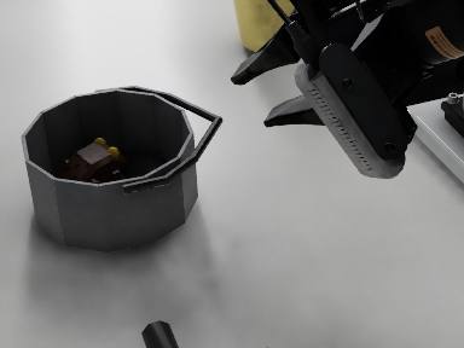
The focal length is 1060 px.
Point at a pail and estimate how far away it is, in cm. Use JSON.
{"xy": [139, 207], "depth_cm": 73.8}
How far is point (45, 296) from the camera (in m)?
0.718
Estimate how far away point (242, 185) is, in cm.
81.9
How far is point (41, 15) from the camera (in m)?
1.037
